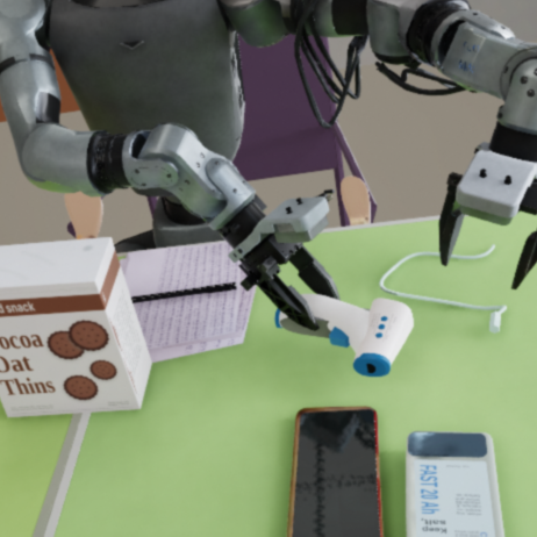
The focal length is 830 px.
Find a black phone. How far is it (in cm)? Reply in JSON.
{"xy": [335, 507], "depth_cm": 68.6}
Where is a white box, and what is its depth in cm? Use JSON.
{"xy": [71, 353], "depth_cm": 80.5}
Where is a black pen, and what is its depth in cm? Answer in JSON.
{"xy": [233, 286], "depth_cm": 98.1}
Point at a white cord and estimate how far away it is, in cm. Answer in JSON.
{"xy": [493, 324], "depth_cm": 83.3}
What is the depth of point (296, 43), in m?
0.84
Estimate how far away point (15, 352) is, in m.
0.81
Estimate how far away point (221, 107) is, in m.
0.99
